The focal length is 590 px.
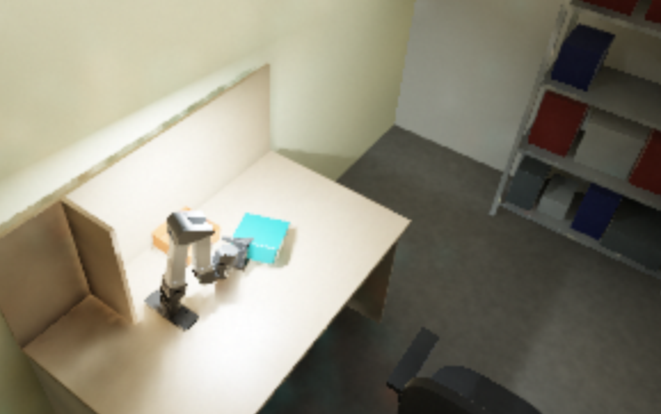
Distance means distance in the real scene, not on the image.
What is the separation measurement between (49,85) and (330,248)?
3.802 feet

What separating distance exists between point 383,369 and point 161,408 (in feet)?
4.064

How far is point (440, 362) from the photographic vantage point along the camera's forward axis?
2.831 metres

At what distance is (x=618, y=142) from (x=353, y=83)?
4.653ft

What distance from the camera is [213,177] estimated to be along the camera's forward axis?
2.403 metres

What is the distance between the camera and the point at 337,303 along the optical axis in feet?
6.972

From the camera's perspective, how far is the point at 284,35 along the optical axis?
96.85 inches

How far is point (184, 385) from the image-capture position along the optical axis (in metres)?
1.870

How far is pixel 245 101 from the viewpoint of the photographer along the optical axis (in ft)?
7.706

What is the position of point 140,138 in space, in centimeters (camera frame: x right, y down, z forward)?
(-65.1, -24.4, 200.5)

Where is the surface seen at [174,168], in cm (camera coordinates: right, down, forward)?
(-57.1, -15.2, 215.7)

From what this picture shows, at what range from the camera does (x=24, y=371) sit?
2058 millimetres

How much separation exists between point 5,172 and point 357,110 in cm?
221.0

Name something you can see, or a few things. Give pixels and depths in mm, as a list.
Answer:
- teal bin (264, 243): 2171 mm

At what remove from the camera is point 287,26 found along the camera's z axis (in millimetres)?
2443
